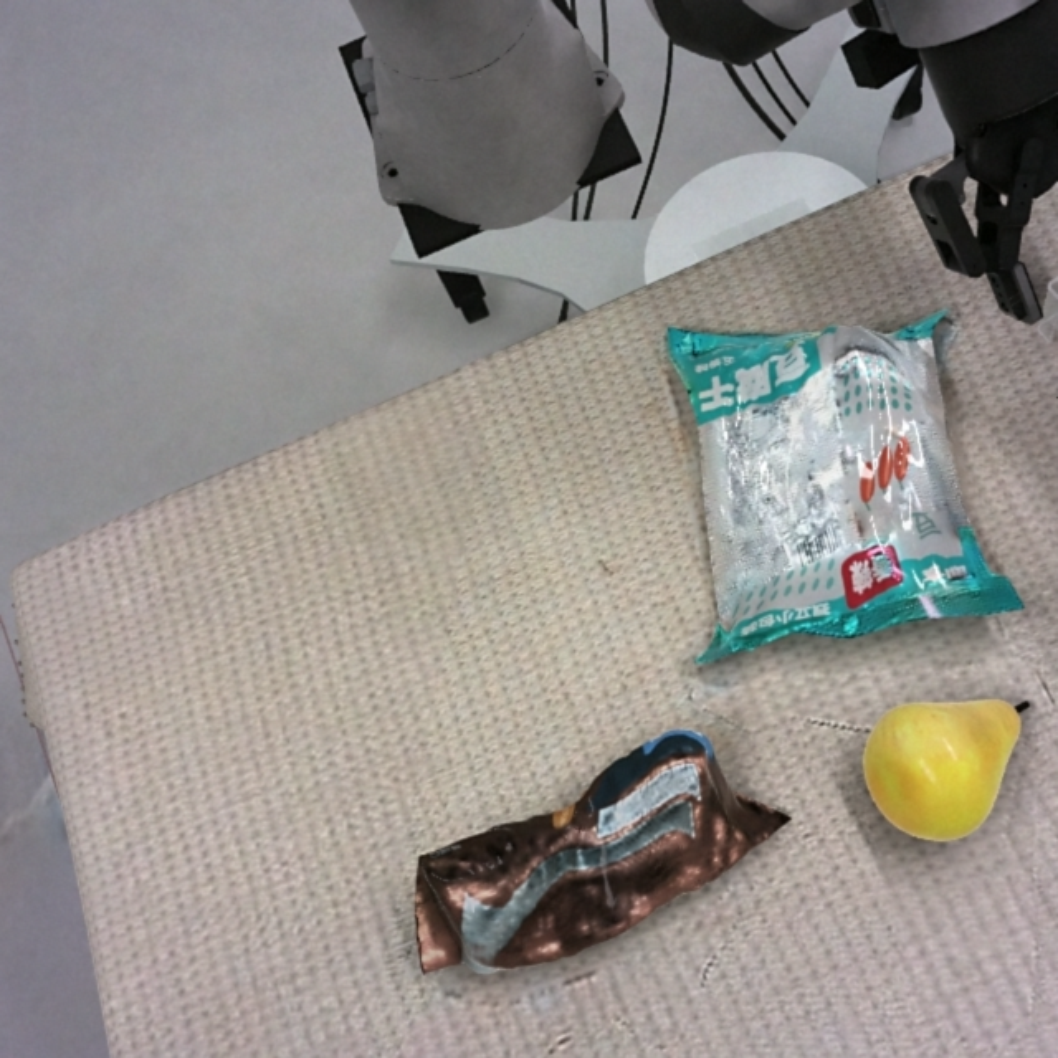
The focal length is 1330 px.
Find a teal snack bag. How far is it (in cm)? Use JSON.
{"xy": [786, 422], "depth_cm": 79.7}
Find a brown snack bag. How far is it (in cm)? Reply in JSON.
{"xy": [526, 878], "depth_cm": 70.9}
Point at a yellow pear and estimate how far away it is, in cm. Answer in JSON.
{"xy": [953, 772], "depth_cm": 67.4}
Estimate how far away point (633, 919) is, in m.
0.724
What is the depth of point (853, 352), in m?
0.787
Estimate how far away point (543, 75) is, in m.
0.847
